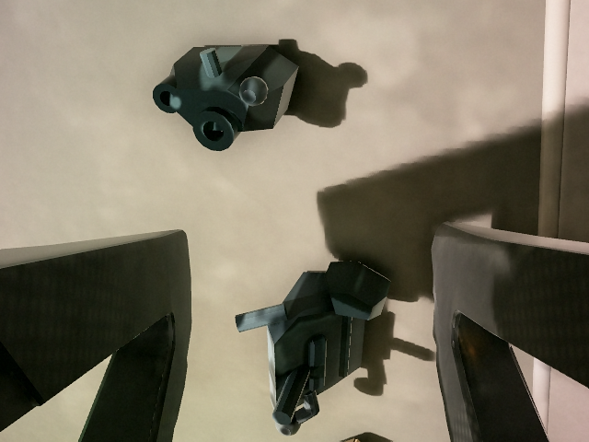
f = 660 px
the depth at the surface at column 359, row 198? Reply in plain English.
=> 10.4 cm from the camera.
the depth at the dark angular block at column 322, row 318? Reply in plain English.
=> 10.7 cm from the camera.
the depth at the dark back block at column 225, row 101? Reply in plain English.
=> 8.7 cm from the camera.
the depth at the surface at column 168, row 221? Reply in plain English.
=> 12.0 cm from the camera.
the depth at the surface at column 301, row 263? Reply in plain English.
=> 11.6 cm from the camera.
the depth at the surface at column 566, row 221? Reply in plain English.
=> 9.4 cm from the camera.
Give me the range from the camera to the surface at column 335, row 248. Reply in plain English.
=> The depth is 11.2 cm.
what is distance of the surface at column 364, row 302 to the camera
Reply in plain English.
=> 10.5 cm from the camera.
